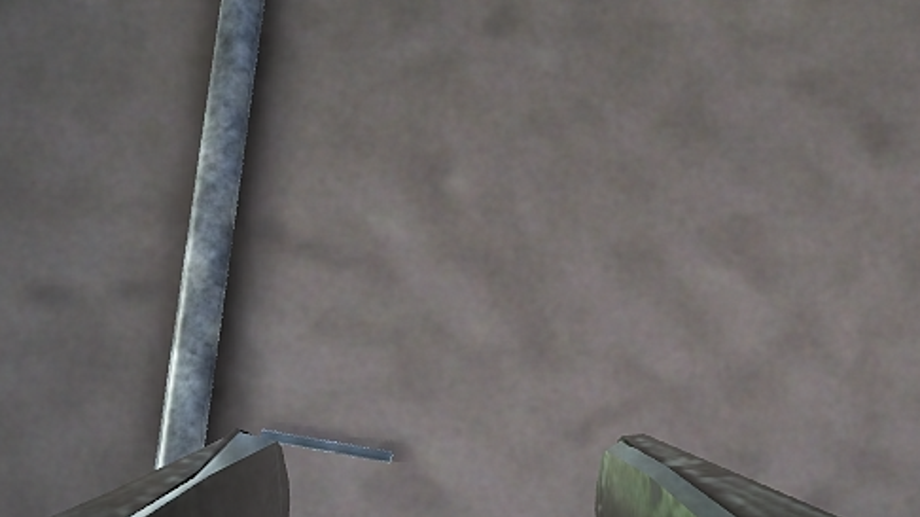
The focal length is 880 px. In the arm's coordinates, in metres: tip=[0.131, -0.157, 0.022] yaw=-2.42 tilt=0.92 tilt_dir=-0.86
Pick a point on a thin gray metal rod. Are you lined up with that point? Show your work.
Thin gray metal rod: at (226, 118)
Going straight down, the gripper lands at: (426, 448)
Gap right in the picture ≈ -0.046 m
Gap up in the picture ≈ 0.074 m
Picture right, in the arm's axes = (cos(yaw), sin(yaw)) = (cos(-2.42), sin(-2.42)) = (-0.751, -0.661)
Picture up, in the arm's axes = (-sin(yaw), cos(yaw)) = (0.661, -0.751)
Move = gap right × picture right + gap up × picture up = -0.046 × (-0.751, -0.661) + 0.074 × (0.661, -0.751) = (0.083, -0.025) m
Goal = tip + move = (0.131, -0.157) + (0.083, -0.025) = (0.214, -0.182) m
Length of the move = √(0.083² + (-0.025)²) = 0.087 m
Lined up (within 0.02 m)? 0.087 ≥ 0.02, so no
